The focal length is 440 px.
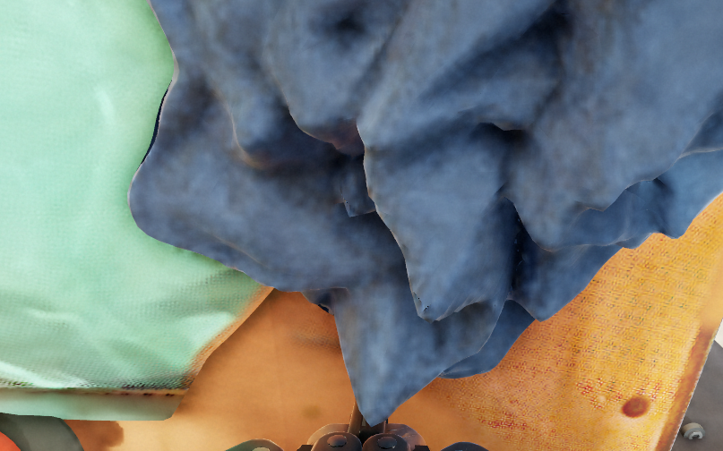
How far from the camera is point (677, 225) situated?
103mm

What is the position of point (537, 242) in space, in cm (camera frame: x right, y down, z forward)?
(3.5, 0.3, 8.6)

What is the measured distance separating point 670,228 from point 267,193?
101 millimetres

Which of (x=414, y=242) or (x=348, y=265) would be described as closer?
(x=414, y=242)

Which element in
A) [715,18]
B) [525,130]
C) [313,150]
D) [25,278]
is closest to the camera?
[715,18]

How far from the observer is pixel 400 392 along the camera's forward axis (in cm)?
11.0

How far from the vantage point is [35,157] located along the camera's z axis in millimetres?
123

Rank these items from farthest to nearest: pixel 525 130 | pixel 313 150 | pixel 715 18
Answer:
1. pixel 313 150
2. pixel 525 130
3. pixel 715 18

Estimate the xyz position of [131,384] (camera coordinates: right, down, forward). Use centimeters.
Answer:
(-8.4, 5.9, 16.5)

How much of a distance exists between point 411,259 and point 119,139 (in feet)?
0.284

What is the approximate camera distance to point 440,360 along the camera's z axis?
0.380ft

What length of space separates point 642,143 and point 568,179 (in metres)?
0.013

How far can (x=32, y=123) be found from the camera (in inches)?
4.72

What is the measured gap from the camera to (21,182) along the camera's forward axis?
0.408 ft

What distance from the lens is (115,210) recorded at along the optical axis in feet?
0.427

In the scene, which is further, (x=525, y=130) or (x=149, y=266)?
(x=149, y=266)

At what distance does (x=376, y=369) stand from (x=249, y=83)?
7.3 cm

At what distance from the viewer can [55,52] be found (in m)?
0.115

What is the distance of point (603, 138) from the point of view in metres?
0.074

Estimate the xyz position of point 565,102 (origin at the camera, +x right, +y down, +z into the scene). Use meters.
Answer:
(0.038, -0.023, 0.081)

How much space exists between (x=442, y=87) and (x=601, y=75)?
2.6 cm

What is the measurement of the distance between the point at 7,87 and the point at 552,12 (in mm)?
127

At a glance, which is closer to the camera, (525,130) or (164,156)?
(525,130)
